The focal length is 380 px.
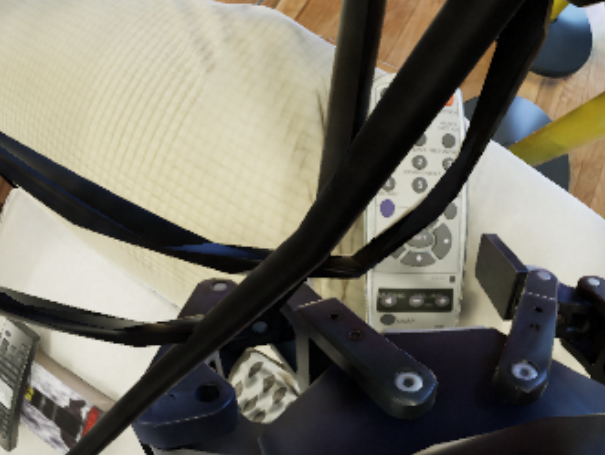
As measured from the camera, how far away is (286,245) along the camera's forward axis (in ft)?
0.13

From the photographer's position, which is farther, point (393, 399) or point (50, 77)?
point (50, 77)

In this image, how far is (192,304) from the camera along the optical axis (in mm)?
103

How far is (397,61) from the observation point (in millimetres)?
851

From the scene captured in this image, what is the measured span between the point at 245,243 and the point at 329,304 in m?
0.11

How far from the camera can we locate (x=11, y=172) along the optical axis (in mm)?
31

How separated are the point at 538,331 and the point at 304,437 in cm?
6.0

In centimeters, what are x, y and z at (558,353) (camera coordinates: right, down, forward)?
(14.5, 7.3, 17.6)

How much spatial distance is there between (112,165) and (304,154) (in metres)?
0.12

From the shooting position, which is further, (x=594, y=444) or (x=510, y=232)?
(x=510, y=232)

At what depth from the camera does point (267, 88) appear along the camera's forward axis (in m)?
0.19

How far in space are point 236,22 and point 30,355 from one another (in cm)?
40.5

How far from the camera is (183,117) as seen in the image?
193 mm

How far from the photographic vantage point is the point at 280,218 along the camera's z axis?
0.613ft

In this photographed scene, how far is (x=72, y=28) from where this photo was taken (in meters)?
0.21

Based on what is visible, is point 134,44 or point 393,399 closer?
point 393,399

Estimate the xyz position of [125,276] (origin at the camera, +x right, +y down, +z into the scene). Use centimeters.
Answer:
(-20.4, 5.6, 40.7)
